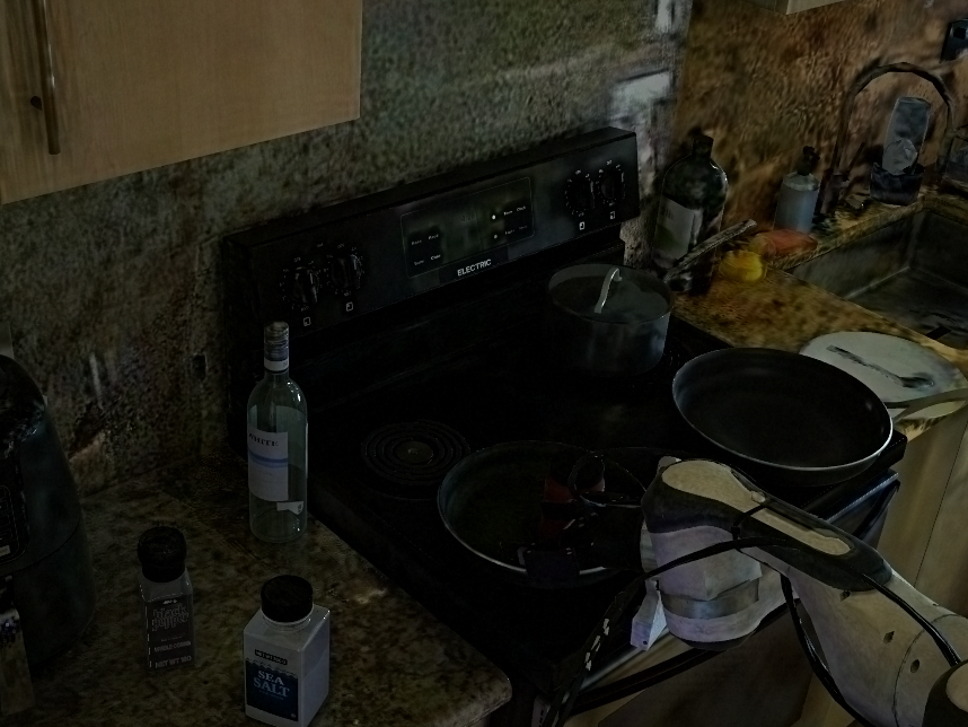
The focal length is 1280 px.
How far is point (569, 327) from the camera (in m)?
1.945
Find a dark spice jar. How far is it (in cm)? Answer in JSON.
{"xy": [168, 611], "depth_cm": 142.8}
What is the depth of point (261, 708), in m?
1.403
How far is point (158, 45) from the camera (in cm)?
117.6
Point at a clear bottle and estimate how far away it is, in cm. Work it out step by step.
Position in the image: (266, 430)
Edge pixels: (247, 441), (306, 441)
Size in pixels = 306 - 247 = 59 px
Actual size: about 7.5 cm
Depth = focal length * actual size / size in pixels = 1280 * 7.5 / 59 = 162.7 cm
